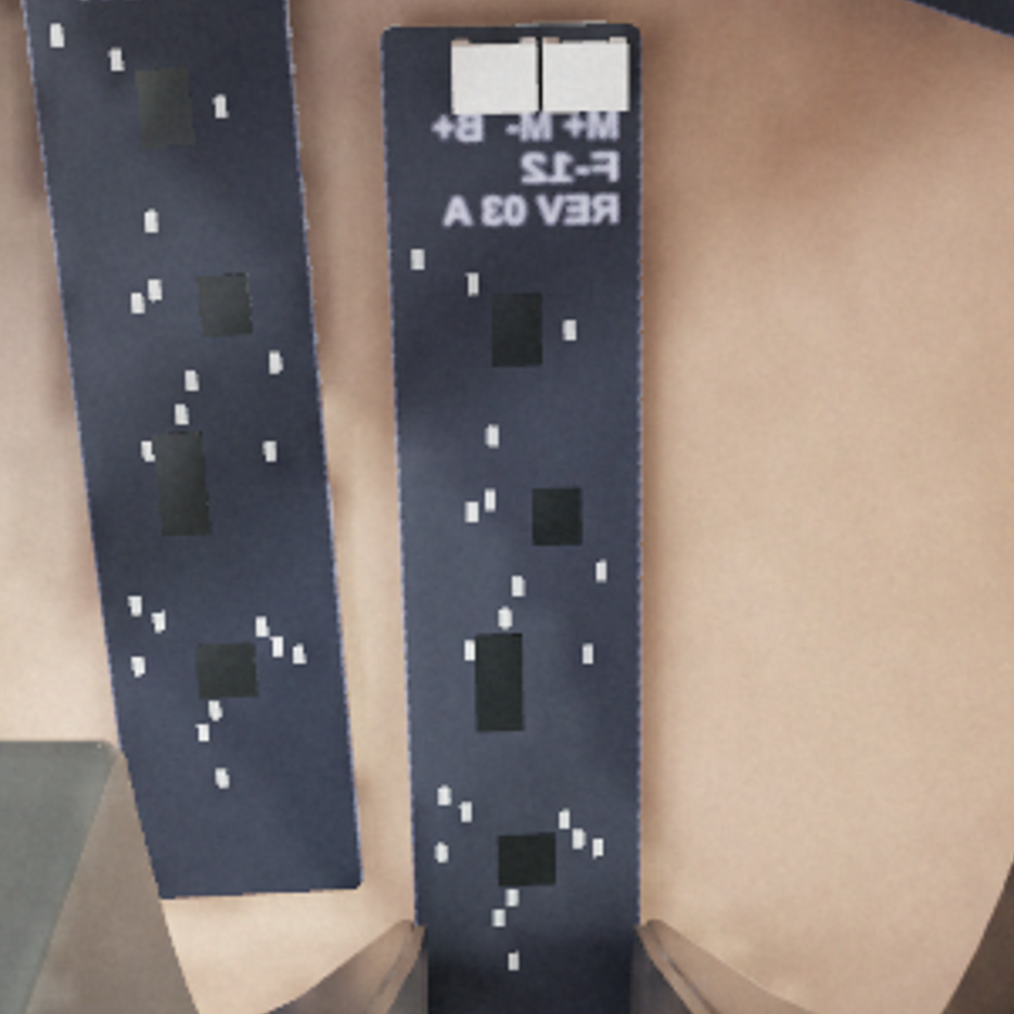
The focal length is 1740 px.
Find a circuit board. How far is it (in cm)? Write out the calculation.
Position in the image: (193, 126)
Edges: (67, 349), (315, 326)
Apparent size = √((315 - 67)² + (349 - 326)²) = 249 px
Physical size ≈ 2.0 cm
Depth = focal length · physical size / apparent size = 1740 · 2.0 / 249 = 14.0 cm
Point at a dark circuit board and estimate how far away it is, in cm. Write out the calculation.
Position in the image: (490, 207)
Edges: (401, 547), (639, 547)
Apparent size = 639 - 401 = 238 px
Physical size ≈ 1.9 cm
Depth = focal length · physical size / apparent size = 1740 · 1.9 / 238 = 13.9 cm
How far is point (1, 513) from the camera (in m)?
0.14
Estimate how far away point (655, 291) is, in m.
0.14
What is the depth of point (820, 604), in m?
0.15
